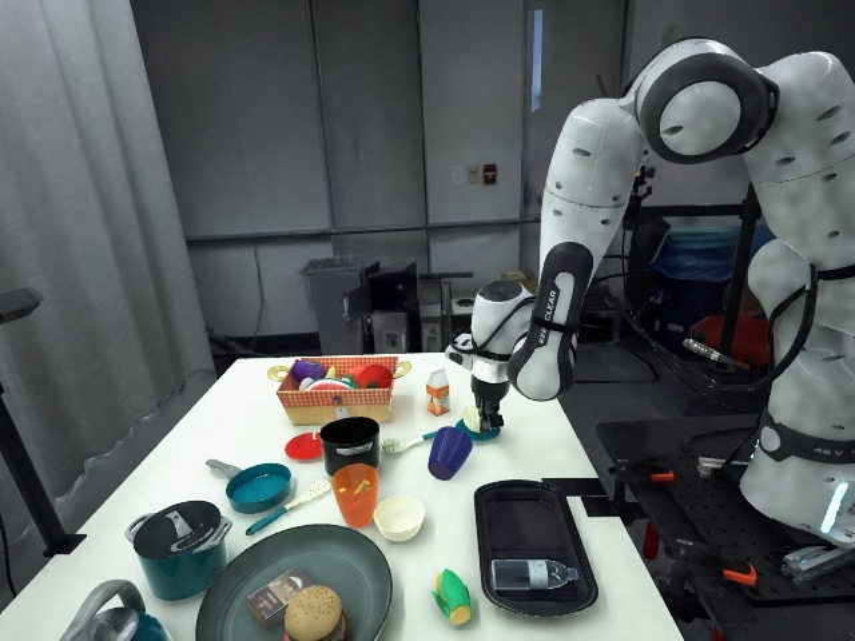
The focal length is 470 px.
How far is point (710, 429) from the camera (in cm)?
97.0
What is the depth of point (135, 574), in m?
0.705
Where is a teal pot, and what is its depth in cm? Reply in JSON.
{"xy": [193, 580], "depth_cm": 65.4}
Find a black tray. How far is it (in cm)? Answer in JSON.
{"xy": [504, 530], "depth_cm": 75.7}
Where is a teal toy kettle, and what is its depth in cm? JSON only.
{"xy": [122, 588], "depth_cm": 54.9}
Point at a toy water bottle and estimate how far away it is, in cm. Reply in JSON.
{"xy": [557, 574], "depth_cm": 64.2}
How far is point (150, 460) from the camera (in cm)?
97.8
